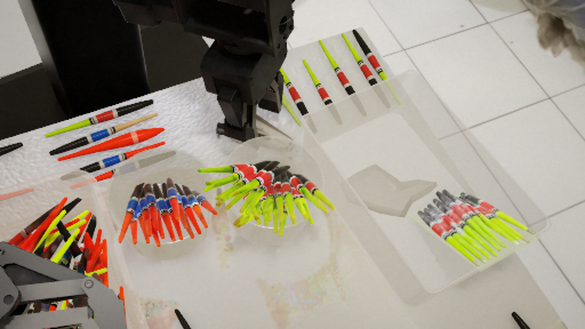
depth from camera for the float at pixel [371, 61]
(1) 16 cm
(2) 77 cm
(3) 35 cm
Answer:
(2)
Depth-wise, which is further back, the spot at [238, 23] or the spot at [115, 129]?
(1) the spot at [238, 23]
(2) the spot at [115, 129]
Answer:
(2)
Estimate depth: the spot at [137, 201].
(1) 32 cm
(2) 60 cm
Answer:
(2)
